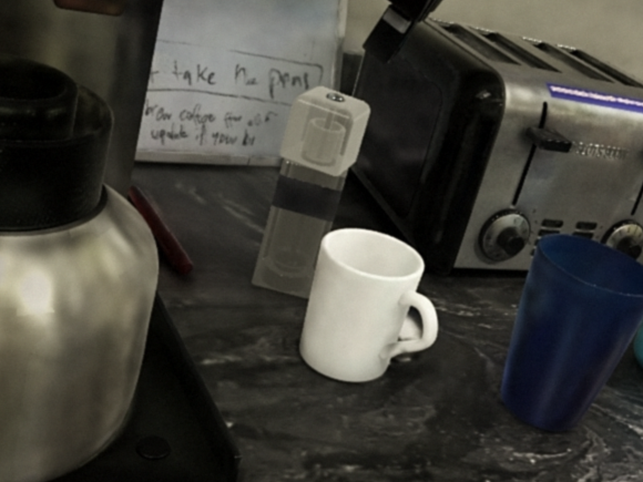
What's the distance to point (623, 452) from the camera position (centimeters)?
58.9
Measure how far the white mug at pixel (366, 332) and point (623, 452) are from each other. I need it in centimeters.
20.1
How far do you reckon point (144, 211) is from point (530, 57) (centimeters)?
39.3
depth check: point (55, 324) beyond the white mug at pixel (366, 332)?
nope
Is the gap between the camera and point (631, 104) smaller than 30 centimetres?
nope
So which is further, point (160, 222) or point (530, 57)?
point (530, 57)
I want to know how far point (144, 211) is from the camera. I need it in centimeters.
73.0
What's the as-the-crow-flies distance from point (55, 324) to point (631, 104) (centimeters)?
55.8
